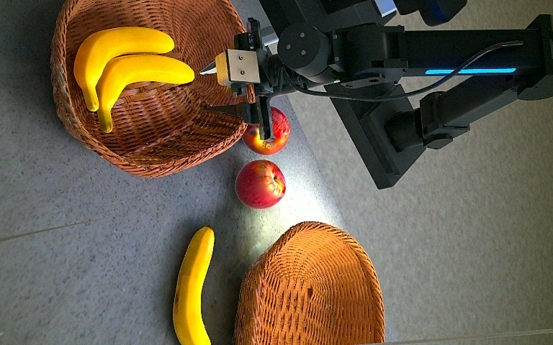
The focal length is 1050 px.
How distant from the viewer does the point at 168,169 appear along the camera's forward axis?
4.693 feet

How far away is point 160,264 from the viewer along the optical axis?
148.3 centimetres

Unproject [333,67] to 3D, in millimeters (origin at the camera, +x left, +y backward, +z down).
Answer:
(-74, -1353, -136)

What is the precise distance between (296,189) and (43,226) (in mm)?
499

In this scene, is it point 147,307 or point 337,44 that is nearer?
point 337,44

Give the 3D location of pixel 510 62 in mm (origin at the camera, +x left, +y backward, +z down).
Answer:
(-307, -1374, -144)

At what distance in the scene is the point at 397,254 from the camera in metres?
3.214

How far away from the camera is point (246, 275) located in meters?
1.570

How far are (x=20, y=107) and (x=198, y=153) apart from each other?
0.258 meters

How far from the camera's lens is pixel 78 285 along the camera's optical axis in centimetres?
137.5

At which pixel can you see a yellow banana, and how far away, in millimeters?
(114, 72), 1428 millimeters

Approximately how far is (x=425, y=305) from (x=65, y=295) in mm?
2068

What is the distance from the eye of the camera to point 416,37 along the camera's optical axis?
136.5cm

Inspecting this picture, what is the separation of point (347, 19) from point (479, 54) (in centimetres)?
47.8

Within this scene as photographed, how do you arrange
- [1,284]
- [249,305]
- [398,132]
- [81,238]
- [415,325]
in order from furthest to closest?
[415,325], [398,132], [249,305], [81,238], [1,284]

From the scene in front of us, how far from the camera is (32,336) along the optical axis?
1312 millimetres

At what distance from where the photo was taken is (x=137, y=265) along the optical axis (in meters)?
1.454

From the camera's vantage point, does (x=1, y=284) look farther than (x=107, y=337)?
No

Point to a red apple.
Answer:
(266,187)
